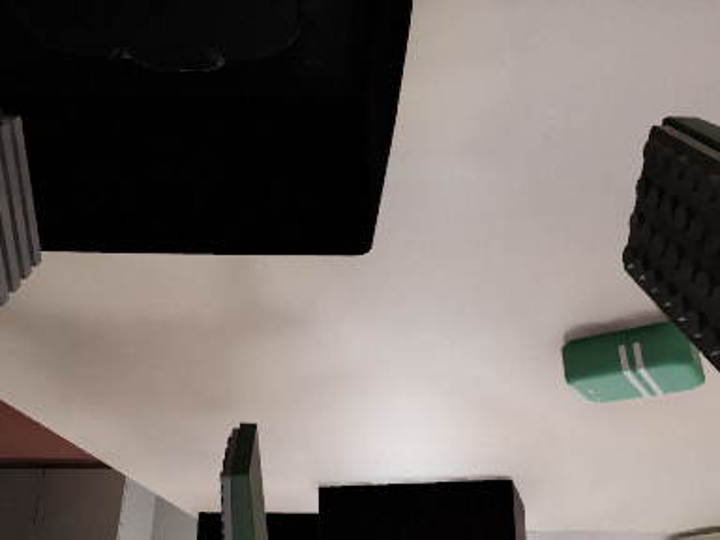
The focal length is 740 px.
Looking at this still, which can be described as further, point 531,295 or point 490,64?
point 531,295

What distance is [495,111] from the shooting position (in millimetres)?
205

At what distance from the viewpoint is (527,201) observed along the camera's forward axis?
24.4 cm

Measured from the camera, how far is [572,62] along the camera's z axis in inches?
7.42

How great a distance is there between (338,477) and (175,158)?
469mm

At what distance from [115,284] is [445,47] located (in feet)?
0.583

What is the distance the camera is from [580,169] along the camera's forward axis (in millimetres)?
229

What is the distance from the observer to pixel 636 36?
181 millimetres

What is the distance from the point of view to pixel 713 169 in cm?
8.8

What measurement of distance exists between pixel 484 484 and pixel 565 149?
0.443m

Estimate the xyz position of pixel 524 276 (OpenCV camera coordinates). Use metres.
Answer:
(0.064, 0.003, 0.291)

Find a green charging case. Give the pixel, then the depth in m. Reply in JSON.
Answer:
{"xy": [651, 349], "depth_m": 0.323}

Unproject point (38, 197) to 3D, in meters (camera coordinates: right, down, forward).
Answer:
(-0.081, -0.018, 0.182)

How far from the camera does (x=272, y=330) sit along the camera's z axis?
0.340 metres

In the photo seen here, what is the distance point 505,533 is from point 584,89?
47.0 cm

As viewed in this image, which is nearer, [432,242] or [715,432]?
[432,242]

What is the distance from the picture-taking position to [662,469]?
57.0cm

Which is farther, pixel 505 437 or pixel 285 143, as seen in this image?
pixel 505 437
